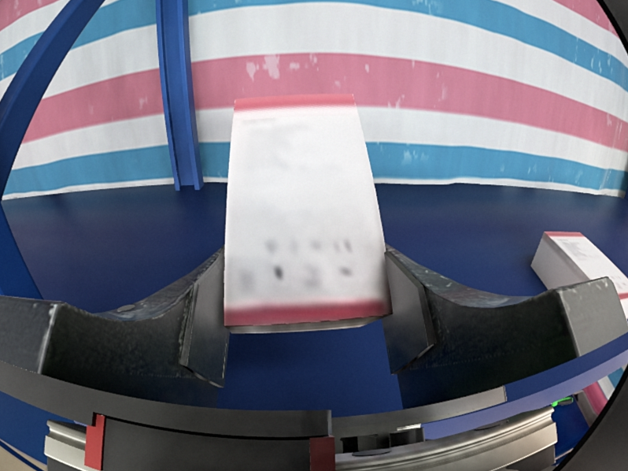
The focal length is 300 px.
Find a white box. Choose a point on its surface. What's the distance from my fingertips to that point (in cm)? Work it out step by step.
Where the fingertips would meet: at (301, 242), depth ≈ 14.4 cm
White box: at (291, 210), depth ≈ 13.4 cm
Ahead = object depth - fingertip depth = 13.4 - 14.4 = -1.0 cm
Right of the fingertips ≈ -0.5 cm
Down from the fingertips ≈ -1.4 cm
Straight-line distance = sqrt(ahead^2 + right^2 + down^2) = sqrt((-1.0)^2 + (-0.5)^2 + (-1.4)^2) = 1.8 cm
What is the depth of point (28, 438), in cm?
52.9
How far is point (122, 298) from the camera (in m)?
0.253
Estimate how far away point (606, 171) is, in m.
0.454
